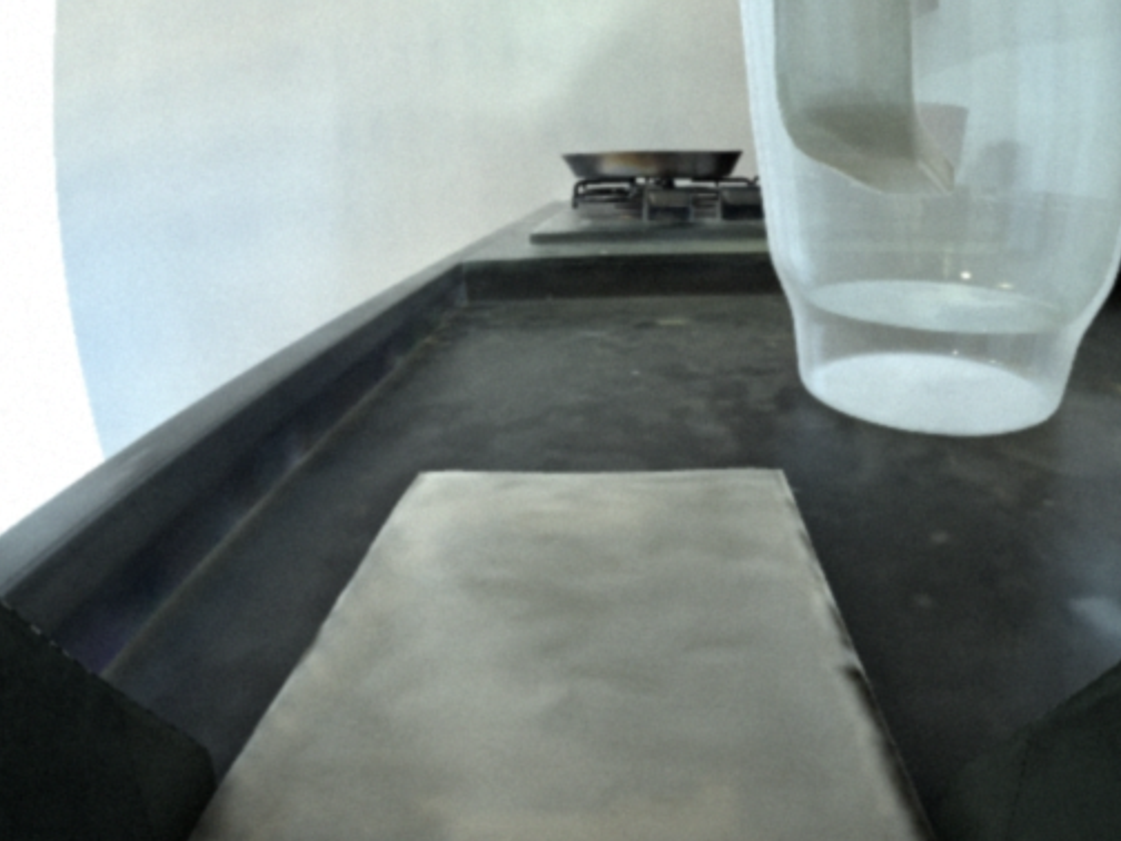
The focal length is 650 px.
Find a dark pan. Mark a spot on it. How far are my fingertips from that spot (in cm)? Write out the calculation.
Where the fingertips would meet: at (558, 790), depth ≈ 5.7 cm
Dark pan: at (599, 161), depth ≈ 62.1 cm
Forward = object depth - fingertip depth = 62.1 - 5.7 = 56.4 cm
Right of the fingertips ≈ -2.0 cm
Down from the fingertips ≈ -21.6 cm
Straight-line distance = √(forward² + right² + down²) = √(56.4² + (-2.0)² + (-21.6)²) = 60.4 cm
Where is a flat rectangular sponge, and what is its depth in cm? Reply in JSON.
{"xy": [663, 828], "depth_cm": 5.2}
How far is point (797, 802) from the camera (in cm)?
5.4
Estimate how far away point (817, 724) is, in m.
0.064
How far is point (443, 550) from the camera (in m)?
0.103
